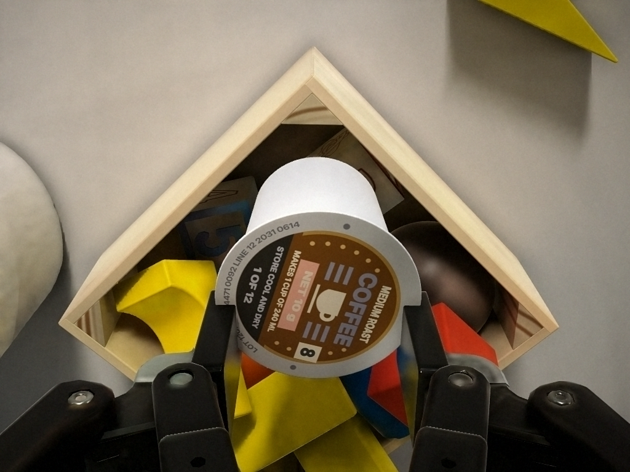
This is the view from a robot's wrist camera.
### How far does the coffee pod at (314, 235) lie from the point of view of this shot?
[A] 53.7 in
[B] 26.5 in
[C] 13.1 in
[D] 6.5 in
D

### Am I right that the coffee pod at (314, 235) is wider than 2.4 in?
[A] No
[B] Yes
A

